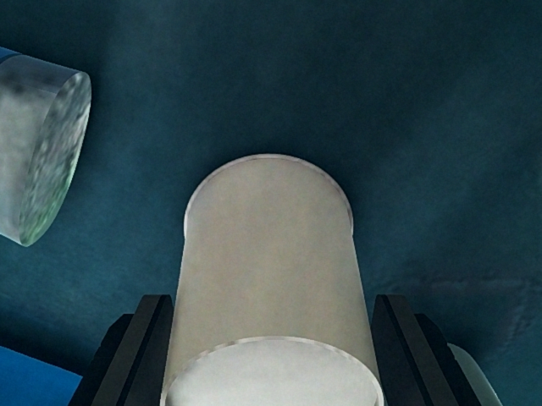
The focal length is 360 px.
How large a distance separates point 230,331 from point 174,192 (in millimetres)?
85

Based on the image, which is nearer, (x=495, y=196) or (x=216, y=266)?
(x=216, y=266)

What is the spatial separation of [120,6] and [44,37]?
0.029 m

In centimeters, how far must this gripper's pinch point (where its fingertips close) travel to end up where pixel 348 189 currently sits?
6.6

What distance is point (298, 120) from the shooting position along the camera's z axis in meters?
0.136

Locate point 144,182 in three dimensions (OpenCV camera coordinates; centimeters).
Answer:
(-5.1, -0.8, 14.6)

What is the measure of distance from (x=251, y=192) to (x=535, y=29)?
0.110m

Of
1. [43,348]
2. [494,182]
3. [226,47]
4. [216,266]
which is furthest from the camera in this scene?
[43,348]

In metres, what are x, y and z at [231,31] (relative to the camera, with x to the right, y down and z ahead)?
(-0.013, -0.057, 0.122)

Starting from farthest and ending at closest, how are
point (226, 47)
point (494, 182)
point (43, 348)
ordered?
1. point (43, 348)
2. point (494, 182)
3. point (226, 47)

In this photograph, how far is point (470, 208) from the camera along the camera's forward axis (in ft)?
0.506

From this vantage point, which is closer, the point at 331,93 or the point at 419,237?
the point at 331,93

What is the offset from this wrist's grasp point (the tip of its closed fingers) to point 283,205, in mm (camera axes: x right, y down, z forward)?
(3, -34, 6)

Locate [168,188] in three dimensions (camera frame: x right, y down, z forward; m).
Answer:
(-0.041, -0.006, 0.148)

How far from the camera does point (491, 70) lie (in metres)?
0.129

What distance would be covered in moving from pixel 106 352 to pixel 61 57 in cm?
9.9

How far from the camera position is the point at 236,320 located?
7.8 centimetres

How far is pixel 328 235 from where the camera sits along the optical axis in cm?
10.9

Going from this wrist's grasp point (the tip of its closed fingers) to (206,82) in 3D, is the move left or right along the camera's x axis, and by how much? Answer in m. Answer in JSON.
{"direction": "left", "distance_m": 0.024}

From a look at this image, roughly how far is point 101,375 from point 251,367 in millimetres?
35

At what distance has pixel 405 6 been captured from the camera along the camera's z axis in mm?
119

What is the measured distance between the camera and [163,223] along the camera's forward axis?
0.155 meters

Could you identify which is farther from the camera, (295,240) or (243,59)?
(243,59)

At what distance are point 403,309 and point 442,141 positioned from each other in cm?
7.5

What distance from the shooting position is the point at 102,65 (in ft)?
0.413

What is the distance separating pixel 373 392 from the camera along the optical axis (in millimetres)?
89

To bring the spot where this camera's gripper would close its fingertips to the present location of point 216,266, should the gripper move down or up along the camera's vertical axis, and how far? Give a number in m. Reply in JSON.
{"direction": "up", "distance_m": 0.018}
